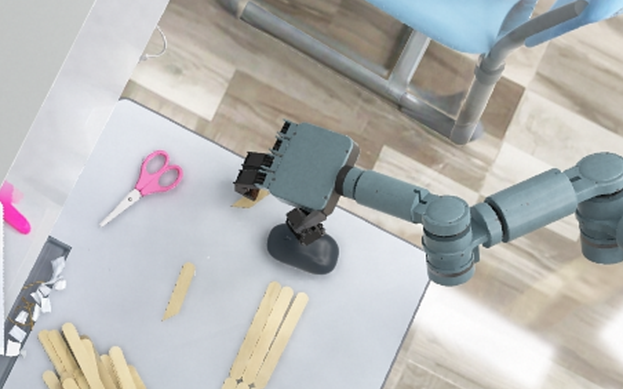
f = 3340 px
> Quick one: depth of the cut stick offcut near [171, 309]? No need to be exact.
4.5 metres.
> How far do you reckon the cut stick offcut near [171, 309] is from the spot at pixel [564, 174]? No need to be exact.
0.6 metres.
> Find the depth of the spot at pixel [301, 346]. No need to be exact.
4.5 metres.
